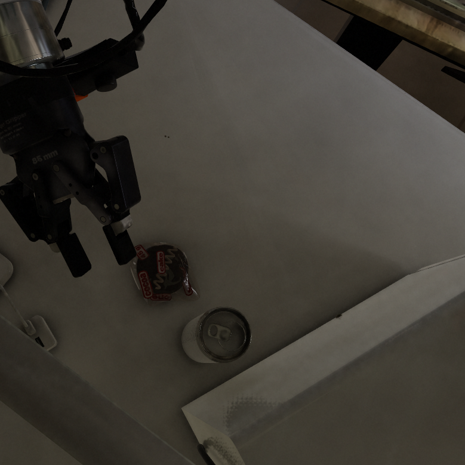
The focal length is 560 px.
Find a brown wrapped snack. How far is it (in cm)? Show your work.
Pixel: (169, 264)
Edge pixels: (150, 242), (173, 300)
Size in the image = √((173 − 150)² + (300 − 242)²) = 62 px
Real size ≈ 7.7 cm
Depth = focal length × real size / size in the image = 560 × 7.7 / 62 = 69.5 cm
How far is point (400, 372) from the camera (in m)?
0.407
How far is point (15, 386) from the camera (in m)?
0.307
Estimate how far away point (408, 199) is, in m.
0.787
